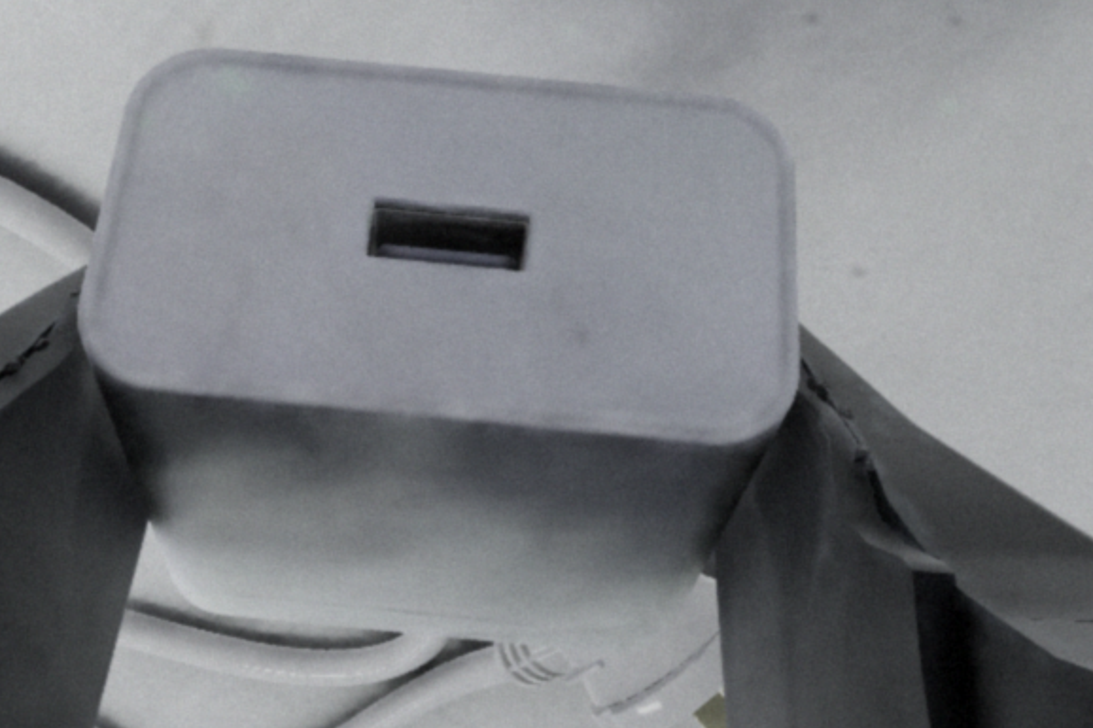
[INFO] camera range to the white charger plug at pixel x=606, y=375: 0.117 metres
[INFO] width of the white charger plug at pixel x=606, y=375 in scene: 0.054 metres
